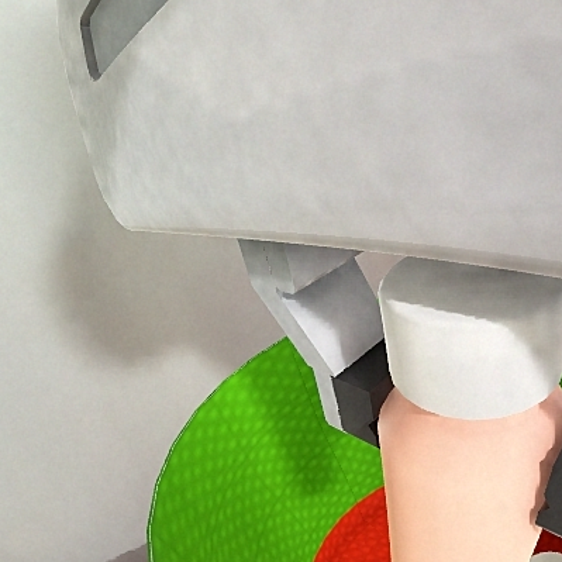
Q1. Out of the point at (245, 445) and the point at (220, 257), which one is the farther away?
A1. the point at (220, 257)

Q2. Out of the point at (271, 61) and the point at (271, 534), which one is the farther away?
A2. the point at (271, 534)

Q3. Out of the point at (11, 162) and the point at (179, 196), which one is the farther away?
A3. the point at (11, 162)

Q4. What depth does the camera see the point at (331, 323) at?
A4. about 8 cm

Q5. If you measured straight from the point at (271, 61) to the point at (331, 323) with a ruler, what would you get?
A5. about 5 cm

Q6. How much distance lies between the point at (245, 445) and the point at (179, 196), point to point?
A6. about 25 cm

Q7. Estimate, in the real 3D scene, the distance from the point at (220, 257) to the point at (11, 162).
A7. about 26 cm

